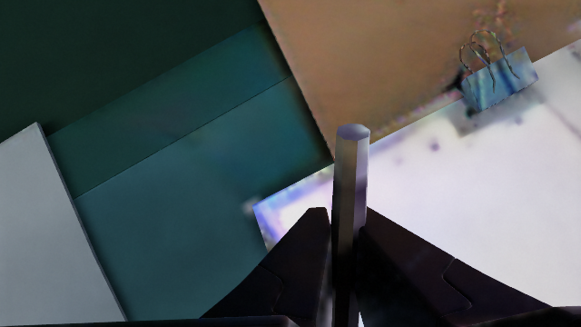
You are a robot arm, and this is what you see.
Operator: Report the point-to-point distance between the light blue binder clip located at [484, 84] and the point at [21, 213].
A. 122 millimeters
B. 366 millimeters
C. 254 millimeters
D. 176 millimeters
Robot: C
Operator: Say the depth of the light blue binder clip located at [484, 84].
A. 250 millimeters
B. 173 millimeters
C. 361 millimeters
Robot: A
Operator: Need depth of the point at [41, 277] from the camera.
A. 239 millimeters
B. 125 millimeters
C. 877 millimeters
D. 458 millimeters
Robot: A
Operator: So how far away from us is the point at [550, 1] in this picture?
A. 796 millimeters
B. 469 millimeters
C. 276 millimeters
D. 1352 millimeters
Robot: C
Operator: What's the depth to the point at [24, 242]?
A. 631 millimeters
B. 242 millimeters
C. 391 millimeters
D. 150 millimeters
Robot: B
